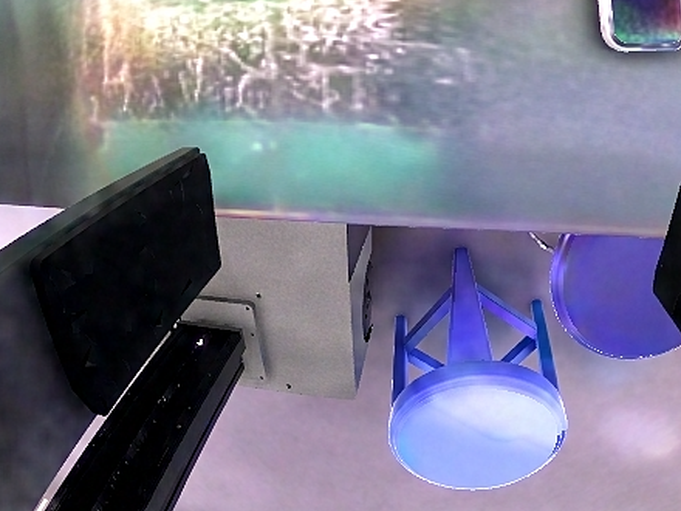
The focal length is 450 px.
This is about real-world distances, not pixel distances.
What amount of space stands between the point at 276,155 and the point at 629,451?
1652mm

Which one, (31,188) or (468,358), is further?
(468,358)

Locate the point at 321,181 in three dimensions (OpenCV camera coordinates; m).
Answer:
(-0.011, -0.041, 0.252)

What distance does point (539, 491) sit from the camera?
1433 mm

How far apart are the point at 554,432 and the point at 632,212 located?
24.82 inches

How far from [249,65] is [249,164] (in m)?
0.06

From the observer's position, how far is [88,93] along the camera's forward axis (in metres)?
0.26

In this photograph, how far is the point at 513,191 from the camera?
0.755ft

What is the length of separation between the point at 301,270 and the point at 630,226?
61.9 cm

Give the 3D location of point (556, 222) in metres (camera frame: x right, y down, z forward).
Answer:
(0.121, -0.018, 0.232)

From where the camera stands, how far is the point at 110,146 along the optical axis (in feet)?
0.89

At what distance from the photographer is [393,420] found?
0.76m

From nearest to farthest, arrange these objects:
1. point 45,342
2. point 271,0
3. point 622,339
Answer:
point 45,342 < point 271,0 < point 622,339

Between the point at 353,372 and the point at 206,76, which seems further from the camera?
the point at 353,372

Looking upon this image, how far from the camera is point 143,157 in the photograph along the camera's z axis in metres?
0.27

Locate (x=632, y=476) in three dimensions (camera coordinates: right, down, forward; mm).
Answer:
(1075, 887, 1331)

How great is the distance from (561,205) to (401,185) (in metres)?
0.09

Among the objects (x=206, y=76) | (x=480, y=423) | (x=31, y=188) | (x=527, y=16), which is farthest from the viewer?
(x=480, y=423)

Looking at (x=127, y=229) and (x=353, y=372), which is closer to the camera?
(x=127, y=229)

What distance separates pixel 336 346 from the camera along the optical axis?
0.85 meters

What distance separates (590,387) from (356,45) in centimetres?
131.2

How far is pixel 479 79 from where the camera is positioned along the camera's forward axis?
208 mm

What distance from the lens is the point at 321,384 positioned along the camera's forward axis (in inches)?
35.83
